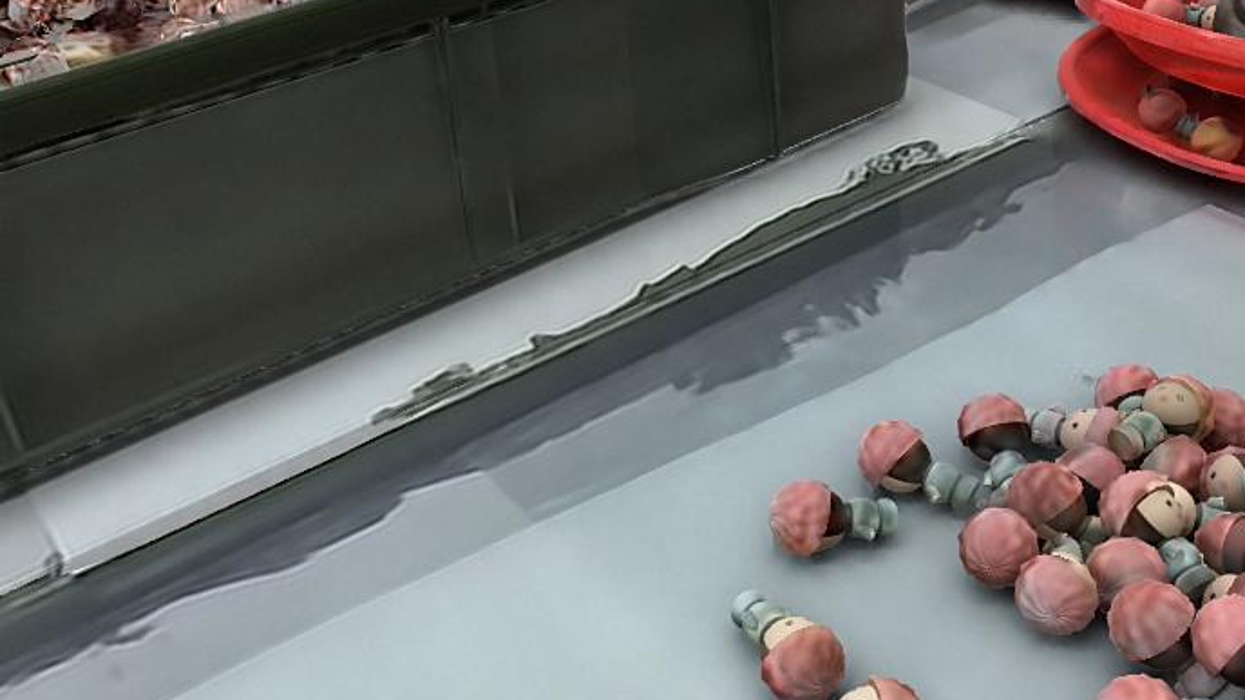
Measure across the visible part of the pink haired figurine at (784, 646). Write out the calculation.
True size ≈ 1.7 cm
Endpoints: (766, 683), (800, 617)
Size in the image = sqrt((800 - 766)^2 + (683 - 617)^2) = 74 px
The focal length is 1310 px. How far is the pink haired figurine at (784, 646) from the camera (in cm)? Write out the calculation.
Depth = focal length * true size / size in the image = 1310 * 1.7 / 74 = 30.1 cm
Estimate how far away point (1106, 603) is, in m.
0.308
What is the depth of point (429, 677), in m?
0.310
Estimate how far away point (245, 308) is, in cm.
40.6
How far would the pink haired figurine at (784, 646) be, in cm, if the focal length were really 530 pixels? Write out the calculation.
Depth = focal length * true size / size in the image = 530 * 1.7 / 74 = 12.2 cm
